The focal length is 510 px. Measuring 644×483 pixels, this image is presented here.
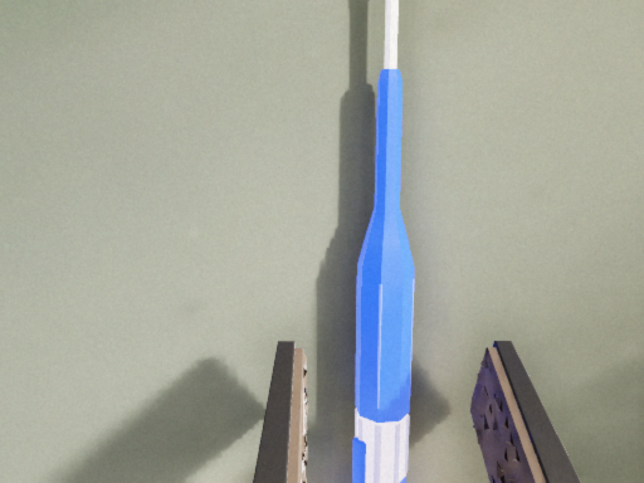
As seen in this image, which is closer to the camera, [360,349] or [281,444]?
[281,444]

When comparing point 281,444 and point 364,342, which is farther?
point 364,342

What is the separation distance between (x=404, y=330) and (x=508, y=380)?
0.089ft

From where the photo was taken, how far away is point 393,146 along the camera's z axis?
123mm

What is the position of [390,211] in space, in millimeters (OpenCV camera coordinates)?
(17, -7, 126)

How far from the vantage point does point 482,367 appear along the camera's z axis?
4.94 inches

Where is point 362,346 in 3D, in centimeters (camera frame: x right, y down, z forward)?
(1.0, 2.7, 13.2)

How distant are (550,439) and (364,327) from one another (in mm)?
48

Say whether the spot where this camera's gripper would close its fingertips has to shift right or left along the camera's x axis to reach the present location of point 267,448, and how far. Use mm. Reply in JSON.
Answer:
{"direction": "left", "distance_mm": 28}

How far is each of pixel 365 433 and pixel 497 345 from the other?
4.2 cm

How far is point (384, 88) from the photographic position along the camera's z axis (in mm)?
121

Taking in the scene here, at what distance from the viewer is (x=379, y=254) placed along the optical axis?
4.95 inches

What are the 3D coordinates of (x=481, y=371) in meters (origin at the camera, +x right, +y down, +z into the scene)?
(0.039, 0.032, 0.126)

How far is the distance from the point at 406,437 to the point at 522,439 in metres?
0.042

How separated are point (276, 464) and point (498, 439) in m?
0.050

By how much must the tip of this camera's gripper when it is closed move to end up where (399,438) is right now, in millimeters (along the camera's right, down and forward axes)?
(3, 17, 4)

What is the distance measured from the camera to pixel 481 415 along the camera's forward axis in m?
0.126

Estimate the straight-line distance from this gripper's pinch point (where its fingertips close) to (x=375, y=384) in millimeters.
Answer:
4

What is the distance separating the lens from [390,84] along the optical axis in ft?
0.395

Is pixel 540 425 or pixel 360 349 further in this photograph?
pixel 360 349

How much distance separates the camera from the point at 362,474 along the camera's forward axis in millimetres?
138

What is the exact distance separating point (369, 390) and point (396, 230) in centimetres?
4.2

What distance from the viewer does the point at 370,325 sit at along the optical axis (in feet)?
0.424

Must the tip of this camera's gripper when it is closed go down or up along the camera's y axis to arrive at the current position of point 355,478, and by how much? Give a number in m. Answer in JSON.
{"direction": "down", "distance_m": 0.029}

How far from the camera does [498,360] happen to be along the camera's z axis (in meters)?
0.119
